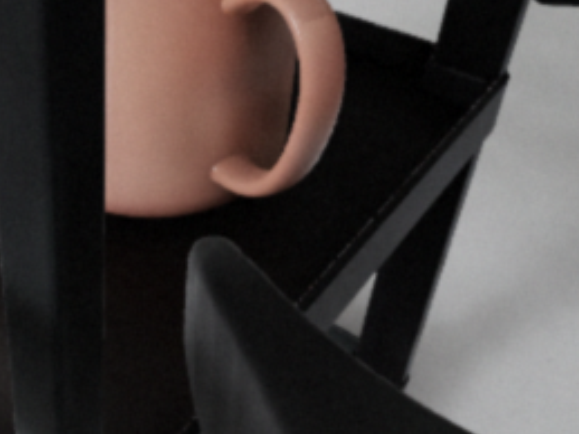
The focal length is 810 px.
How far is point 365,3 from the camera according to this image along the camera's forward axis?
2.402 ft

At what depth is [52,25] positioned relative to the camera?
0.252 feet

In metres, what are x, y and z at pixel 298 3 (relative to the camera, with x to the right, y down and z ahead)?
(0.001, -0.045, 0.175)

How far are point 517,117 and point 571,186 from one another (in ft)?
0.245

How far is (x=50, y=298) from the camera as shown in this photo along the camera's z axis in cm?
10.1

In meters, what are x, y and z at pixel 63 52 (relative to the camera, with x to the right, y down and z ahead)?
(-0.023, -0.017, 0.080)

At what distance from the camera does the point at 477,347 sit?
17.72 inches

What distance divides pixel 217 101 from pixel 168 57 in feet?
0.065

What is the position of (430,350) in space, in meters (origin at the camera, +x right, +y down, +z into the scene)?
(0.063, 0.063, 0.443)

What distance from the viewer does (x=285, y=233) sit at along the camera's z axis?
0.236m

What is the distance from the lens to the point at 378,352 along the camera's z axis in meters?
0.386

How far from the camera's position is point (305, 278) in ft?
0.737

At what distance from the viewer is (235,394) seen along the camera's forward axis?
99mm

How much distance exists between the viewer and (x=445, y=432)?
0.081m
